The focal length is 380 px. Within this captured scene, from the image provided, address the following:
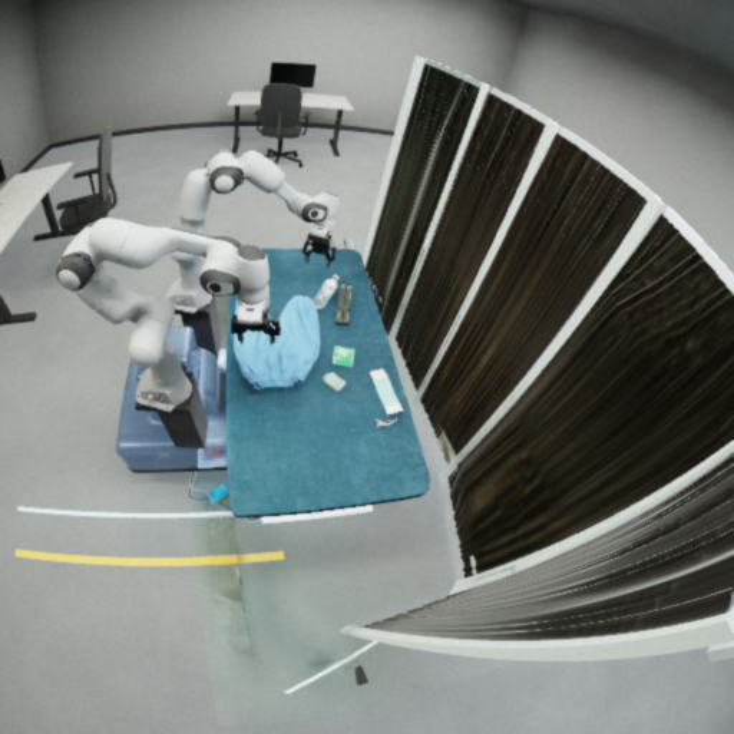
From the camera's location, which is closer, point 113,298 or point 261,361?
point 113,298

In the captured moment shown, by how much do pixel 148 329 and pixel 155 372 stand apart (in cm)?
19.8

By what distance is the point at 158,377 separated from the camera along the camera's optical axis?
3.742ft

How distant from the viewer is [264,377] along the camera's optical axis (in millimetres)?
1393

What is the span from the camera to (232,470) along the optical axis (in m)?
1.18

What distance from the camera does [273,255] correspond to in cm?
189.2

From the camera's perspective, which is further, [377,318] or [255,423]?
[377,318]

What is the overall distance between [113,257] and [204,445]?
0.99 meters

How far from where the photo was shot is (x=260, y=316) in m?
0.94

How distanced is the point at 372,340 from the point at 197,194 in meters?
0.94

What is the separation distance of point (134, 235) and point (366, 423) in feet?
3.27

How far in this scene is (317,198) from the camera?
1.40m

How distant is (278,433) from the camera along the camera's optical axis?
130.1cm

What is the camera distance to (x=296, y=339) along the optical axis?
60.80 inches

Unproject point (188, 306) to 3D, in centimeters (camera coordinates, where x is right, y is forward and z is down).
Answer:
(-79.1, 153.9, -27.0)

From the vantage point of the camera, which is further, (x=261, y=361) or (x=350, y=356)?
(x=350, y=356)

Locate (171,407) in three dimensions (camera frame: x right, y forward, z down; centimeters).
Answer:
(-70.7, 124.1, 14.8)
